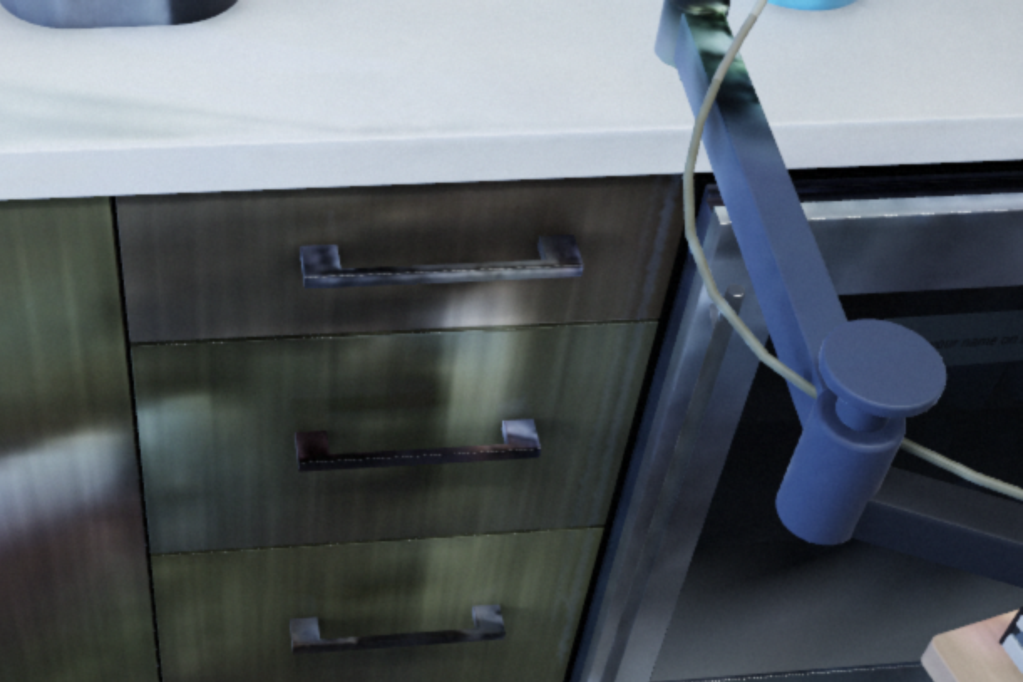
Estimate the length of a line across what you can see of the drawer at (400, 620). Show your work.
Physical span ~ 42.3 cm
Endpoints: (159, 638), (582, 608)
Apparent span = sqrt((582 - 159)**2 + (638 - 608)**2) = 424 px
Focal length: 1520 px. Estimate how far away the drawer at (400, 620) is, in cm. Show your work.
Depth = focal length * physical span / apparent span = 1520 * 42.3 / 424 = 151.6 cm
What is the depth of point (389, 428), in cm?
129.3
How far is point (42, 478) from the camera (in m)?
1.28
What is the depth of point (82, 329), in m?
1.16
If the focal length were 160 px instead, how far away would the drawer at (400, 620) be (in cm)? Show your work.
Depth = focal length * physical span / apparent span = 160 * 42.3 / 424 = 16.0 cm
